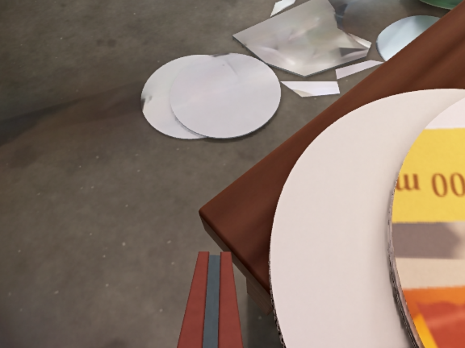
From the hand's current position, pixel column 335, row 266 is to the right.
The distance from the camera to pixel column 430, row 155 is 6.2 inches.
From the fingertips, the distance to pixel column 407, row 130 comes to 5.1 inches.
From the hand's current position, pixel column 430, row 155 is to the right.
The approach depth from the fingertips to pixel column 335, row 266 is about 0.4 inches.
The vertical component of pixel column 430, row 155's offset from the gripper axis, in the wrist image, is 1.4 inches up.
